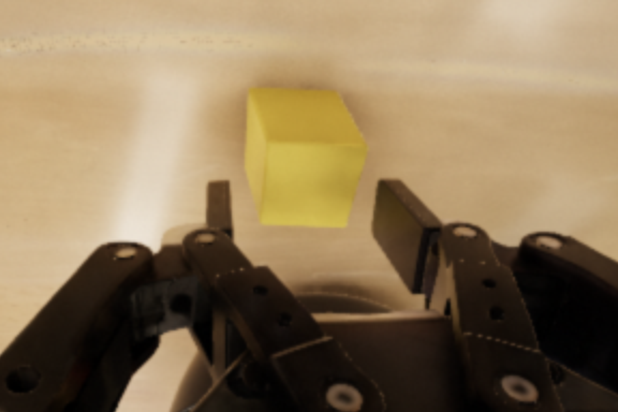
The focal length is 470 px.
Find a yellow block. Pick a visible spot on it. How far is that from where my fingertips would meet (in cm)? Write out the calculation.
Where the fingertips would meet: pixel (299, 204), depth ≈ 16.5 cm
Yellow block: pixel (290, 162), depth ≈ 15.5 cm
Ahead = object depth - fingertip depth = 15.5 - 16.5 = -1.0 cm
Right of the fingertips ≈ -0.4 cm
Down from the fingertips ≈ -1.4 cm
Distance = √(ahead² + right² + down²) = √((-1.0)² + (-0.4)² + (-1.4)²) = 1.8 cm
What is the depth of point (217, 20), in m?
0.155
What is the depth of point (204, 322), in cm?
11.8
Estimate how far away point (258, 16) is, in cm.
15.4
